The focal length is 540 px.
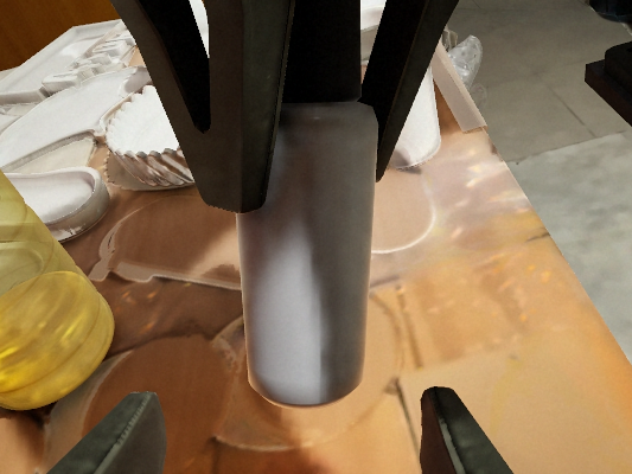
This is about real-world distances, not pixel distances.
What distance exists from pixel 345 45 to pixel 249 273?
0.151 ft

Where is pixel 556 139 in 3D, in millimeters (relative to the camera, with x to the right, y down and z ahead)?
(713, -290, 1586)

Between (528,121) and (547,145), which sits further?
(528,121)

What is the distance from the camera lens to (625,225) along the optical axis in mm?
1284

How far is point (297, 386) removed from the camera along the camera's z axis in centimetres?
10.7

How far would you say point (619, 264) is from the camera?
1.208 m

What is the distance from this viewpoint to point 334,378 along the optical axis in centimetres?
10.8

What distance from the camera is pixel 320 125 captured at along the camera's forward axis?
0.306 ft

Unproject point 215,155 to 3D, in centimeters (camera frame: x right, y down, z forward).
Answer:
(-1.8, -1.4, 9.6)

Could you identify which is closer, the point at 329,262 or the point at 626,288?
the point at 329,262

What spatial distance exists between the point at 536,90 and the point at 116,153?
172.9 cm

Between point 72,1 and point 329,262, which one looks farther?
point 72,1

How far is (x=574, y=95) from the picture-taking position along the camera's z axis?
172.2 centimetres

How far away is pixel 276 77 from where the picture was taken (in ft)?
0.281

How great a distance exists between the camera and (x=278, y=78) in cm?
8.6

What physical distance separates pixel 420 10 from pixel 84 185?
1.140 ft
